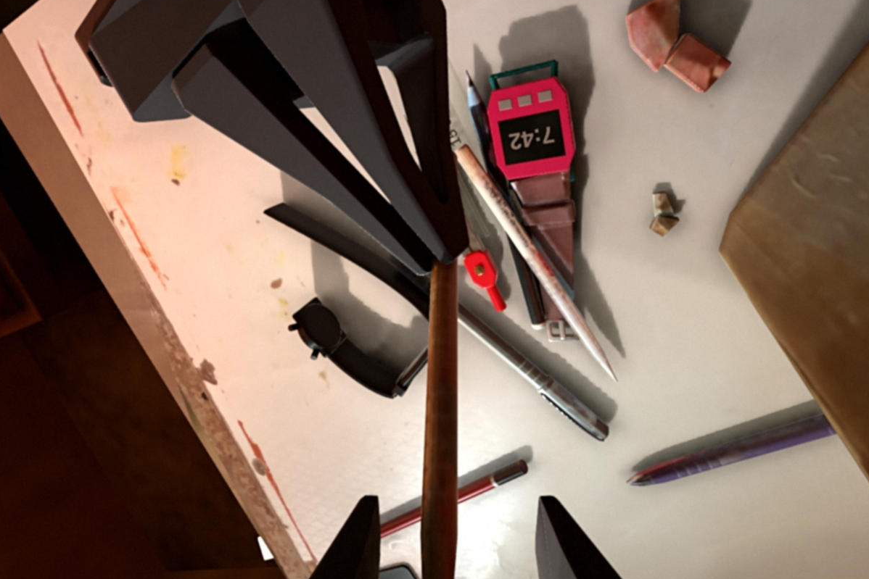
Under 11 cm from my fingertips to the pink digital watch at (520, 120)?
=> no
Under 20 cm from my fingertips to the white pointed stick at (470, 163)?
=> yes
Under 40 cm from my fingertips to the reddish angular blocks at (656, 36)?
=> yes
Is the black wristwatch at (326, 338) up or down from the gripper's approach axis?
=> down
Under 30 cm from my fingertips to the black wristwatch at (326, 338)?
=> yes
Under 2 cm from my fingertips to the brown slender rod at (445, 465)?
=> yes
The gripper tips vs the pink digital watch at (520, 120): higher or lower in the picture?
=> lower
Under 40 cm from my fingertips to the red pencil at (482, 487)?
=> yes
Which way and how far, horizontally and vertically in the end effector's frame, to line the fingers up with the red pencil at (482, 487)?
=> right 2.3 cm and down 16.5 cm
